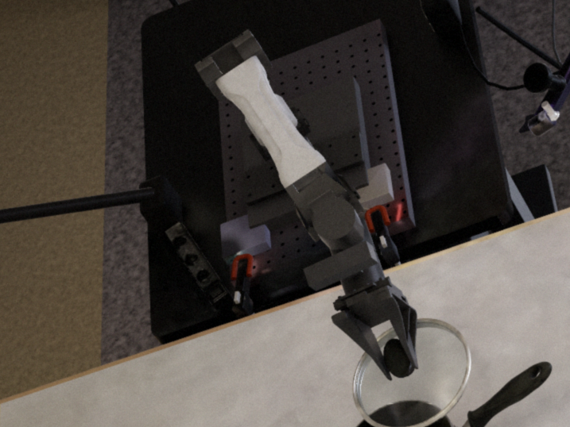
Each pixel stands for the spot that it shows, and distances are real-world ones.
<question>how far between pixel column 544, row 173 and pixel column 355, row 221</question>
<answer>roughly 1.38 metres</answer>
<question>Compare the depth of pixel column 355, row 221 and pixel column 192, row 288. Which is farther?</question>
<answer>pixel column 192, row 288</answer>
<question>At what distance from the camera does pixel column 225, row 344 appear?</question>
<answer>roughly 3.21 metres</answer>
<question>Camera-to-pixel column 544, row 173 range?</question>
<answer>roughly 4.08 metres</answer>
